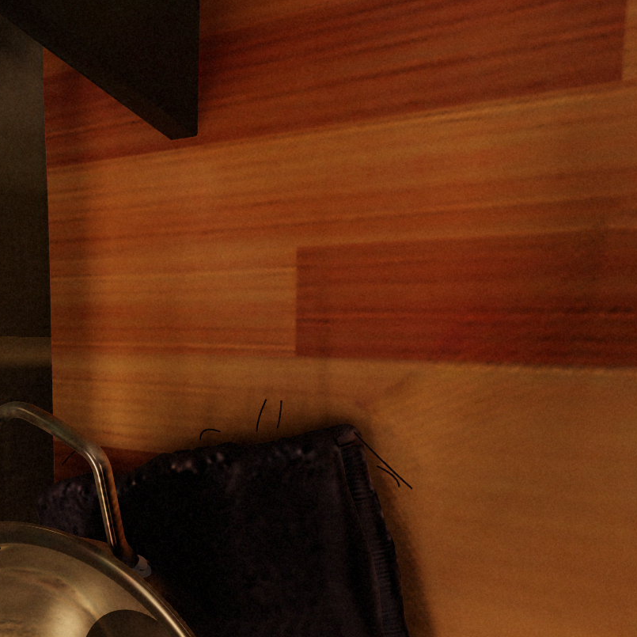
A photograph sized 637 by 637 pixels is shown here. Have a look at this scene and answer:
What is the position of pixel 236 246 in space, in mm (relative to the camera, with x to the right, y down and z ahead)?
(-23, -19, 138)

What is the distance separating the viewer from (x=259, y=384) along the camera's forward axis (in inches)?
5.25

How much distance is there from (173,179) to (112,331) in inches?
1.96

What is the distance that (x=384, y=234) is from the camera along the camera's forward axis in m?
0.124

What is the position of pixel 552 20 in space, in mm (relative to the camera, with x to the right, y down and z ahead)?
(50, -62, 114)

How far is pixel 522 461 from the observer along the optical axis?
0.361 ft

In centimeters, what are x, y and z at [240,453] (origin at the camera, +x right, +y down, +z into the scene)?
(-2.0, 3.5, 12.0)

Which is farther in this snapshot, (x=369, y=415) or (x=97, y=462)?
(x=369, y=415)

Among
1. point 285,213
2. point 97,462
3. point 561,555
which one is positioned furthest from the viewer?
point 285,213

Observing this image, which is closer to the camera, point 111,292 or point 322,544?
point 322,544

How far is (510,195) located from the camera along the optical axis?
0.115 m

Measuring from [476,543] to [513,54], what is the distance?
111 millimetres

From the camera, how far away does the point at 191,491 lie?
12.2cm

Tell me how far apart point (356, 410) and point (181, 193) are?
8.0 cm

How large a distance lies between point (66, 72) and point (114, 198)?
44 mm

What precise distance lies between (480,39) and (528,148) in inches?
1.08

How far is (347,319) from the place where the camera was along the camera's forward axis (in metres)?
0.126

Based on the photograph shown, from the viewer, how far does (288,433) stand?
13.0cm

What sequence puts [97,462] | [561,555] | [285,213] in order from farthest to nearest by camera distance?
[285,213], [561,555], [97,462]

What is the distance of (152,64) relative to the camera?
12.6 centimetres

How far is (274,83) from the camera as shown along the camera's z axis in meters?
0.136

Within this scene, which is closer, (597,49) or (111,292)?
(597,49)

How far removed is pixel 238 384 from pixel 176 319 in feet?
0.091
